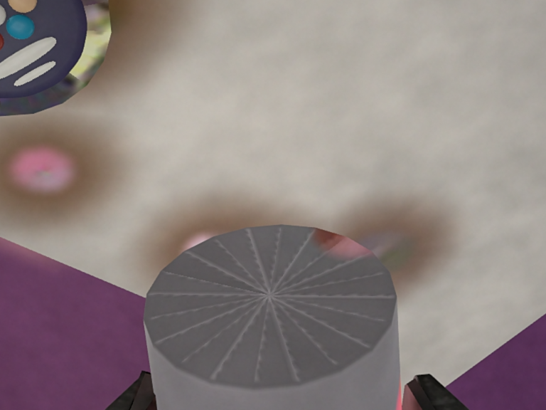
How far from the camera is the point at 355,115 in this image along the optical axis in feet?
0.894

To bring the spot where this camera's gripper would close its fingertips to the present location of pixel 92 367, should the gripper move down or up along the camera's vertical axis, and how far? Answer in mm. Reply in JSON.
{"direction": "down", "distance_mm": 23}

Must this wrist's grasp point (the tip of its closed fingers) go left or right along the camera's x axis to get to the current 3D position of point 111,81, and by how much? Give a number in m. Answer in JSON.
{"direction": "left", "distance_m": 0.051}

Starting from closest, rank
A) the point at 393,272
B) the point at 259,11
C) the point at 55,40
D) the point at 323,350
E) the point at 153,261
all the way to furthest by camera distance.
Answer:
1. the point at 323,350
2. the point at 55,40
3. the point at 259,11
4. the point at 153,261
5. the point at 393,272

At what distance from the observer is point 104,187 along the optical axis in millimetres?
270

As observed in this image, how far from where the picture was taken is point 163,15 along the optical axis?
236 millimetres

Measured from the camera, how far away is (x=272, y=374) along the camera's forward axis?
0.370ft

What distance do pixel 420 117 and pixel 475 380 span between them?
0.496 feet

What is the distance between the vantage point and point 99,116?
9.93 inches

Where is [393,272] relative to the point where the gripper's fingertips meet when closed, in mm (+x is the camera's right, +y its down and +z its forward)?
(47, -2, 182)

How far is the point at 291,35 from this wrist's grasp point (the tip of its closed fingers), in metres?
0.133

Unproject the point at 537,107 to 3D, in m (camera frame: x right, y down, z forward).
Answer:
(0.094, -0.035, 0.287)

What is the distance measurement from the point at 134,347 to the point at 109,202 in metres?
0.051

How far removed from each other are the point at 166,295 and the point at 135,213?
0.153 metres

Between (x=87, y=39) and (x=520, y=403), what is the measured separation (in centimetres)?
25.6

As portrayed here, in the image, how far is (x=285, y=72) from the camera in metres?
0.256

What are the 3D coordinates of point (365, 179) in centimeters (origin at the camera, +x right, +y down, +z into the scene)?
(3.3, -0.9, 29.1)

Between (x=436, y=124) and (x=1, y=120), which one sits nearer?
(x=1, y=120)

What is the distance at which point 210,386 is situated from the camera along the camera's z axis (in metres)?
0.113

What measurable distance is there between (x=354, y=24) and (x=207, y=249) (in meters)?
0.134

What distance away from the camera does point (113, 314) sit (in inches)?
11.22

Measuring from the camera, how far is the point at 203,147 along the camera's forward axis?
10.54 inches

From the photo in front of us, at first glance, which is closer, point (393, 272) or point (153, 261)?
point (153, 261)

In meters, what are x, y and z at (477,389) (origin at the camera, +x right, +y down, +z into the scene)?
(0.094, 0.085, 0.368)

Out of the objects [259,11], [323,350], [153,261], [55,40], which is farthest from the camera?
[153,261]

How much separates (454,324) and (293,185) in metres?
0.116

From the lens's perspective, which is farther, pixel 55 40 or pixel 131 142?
pixel 131 142
